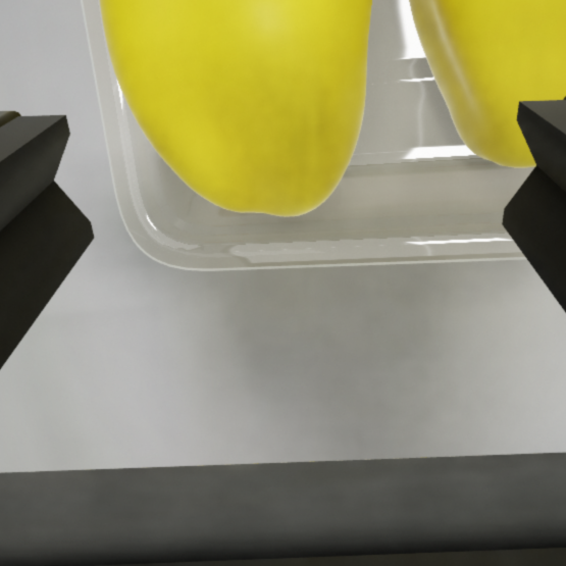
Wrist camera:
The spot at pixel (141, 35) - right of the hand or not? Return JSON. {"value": false}
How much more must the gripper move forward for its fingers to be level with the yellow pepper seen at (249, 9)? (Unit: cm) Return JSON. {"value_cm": 3.1}
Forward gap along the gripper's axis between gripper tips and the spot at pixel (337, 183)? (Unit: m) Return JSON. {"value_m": 0.050}
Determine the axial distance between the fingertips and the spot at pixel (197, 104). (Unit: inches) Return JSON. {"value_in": 1.6}
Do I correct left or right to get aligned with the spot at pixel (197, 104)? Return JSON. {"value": "left"}
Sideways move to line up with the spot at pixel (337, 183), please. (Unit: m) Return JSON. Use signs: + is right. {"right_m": 0.010}
